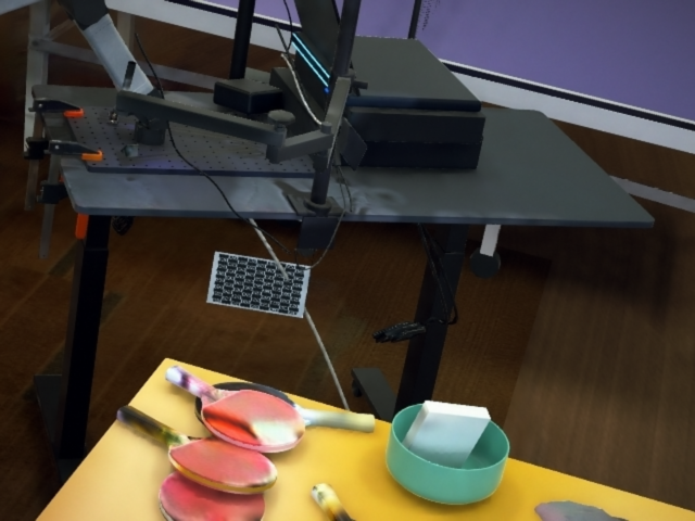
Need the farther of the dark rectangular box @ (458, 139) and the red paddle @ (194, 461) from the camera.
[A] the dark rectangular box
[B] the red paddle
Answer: A
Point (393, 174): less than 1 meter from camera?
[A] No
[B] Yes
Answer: A
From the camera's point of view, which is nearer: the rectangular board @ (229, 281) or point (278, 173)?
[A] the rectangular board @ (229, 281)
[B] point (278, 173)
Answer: B
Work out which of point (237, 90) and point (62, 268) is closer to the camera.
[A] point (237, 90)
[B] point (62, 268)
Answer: A
